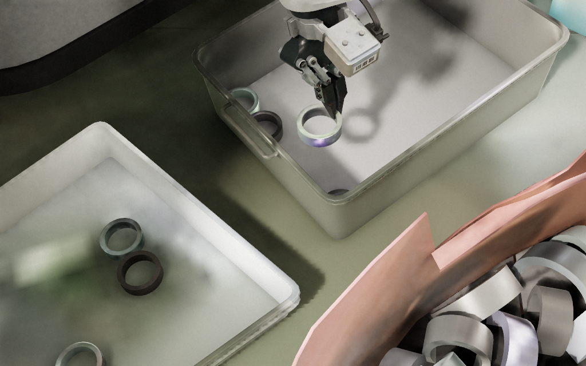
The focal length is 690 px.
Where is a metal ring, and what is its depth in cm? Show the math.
Pixel: (319, 143)
Edges: (297, 126), (342, 124)
Size in pixels = sqrt((342 - 297)^2 + (126 - 124)^2) = 45 px
True size ≈ 5.2 cm
Distance from the camera = focal length * true size / size in pixels = 690 * 5.2 / 45 = 79.7 cm
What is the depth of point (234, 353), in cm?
76.8
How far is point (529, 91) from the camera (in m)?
0.900
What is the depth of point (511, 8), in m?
0.908
